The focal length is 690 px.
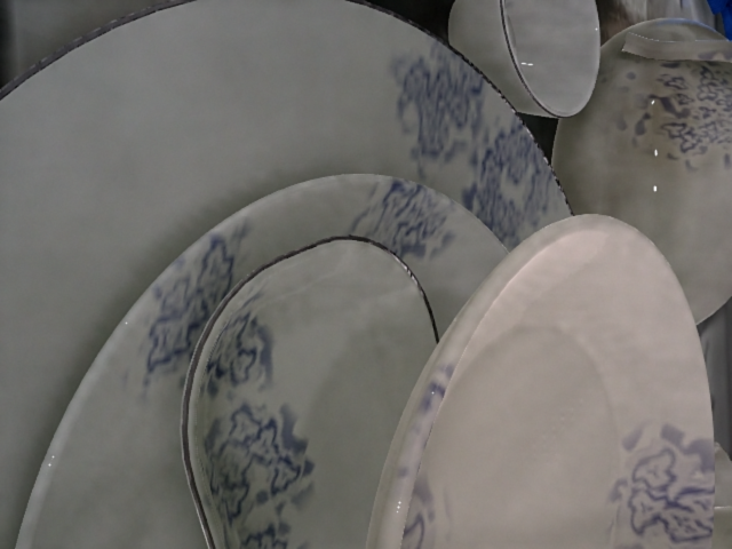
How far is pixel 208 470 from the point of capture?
0.148 m

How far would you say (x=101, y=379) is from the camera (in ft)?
0.416

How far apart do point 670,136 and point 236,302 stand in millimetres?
193

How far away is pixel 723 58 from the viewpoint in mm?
257

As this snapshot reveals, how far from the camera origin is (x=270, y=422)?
0.165 m

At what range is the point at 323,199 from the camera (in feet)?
0.556

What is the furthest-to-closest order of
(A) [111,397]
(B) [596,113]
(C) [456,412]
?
(B) [596,113] > (A) [111,397] > (C) [456,412]

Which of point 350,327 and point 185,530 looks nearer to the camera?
point 185,530

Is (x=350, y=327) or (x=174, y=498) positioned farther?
(x=350, y=327)

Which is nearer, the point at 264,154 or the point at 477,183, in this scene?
the point at 264,154

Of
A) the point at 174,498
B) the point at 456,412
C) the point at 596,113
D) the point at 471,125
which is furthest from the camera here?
the point at 596,113

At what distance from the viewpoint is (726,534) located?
0.312 metres

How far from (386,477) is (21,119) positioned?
9.0 cm

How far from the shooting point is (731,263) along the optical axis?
0.936 ft

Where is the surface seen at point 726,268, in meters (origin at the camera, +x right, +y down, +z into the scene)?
(0.150, -0.003, 0.285)

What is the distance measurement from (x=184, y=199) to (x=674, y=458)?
126mm

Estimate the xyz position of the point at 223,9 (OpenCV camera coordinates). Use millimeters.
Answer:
(-32, -59, 152)

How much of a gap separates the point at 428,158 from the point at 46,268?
0.395 ft

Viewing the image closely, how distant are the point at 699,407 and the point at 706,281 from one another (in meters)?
0.145

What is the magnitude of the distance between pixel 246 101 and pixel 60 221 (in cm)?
5.3

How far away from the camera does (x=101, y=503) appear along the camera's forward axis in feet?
0.445

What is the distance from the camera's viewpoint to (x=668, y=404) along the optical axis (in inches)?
6.14

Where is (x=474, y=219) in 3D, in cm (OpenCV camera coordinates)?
(3.3, -1.7, 21.1)
